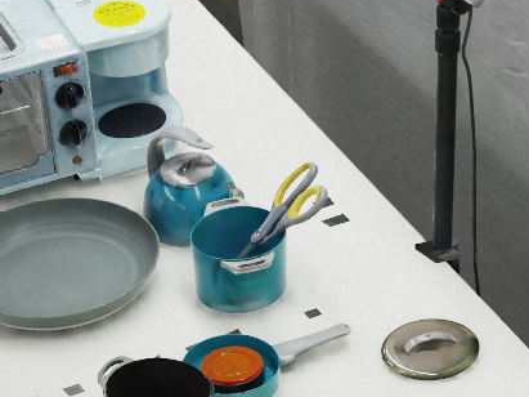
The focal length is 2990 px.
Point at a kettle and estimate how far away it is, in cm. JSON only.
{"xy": [173, 172], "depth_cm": 361.5}
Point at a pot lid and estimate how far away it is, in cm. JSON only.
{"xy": [448, 347], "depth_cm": 340.0}
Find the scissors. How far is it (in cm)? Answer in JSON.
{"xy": [281, 221], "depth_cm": 348.7}
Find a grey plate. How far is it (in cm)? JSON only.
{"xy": [97, 246], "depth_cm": 361.5}
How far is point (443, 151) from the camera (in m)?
3.50
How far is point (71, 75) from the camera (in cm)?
364.0
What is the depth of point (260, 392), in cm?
333.1
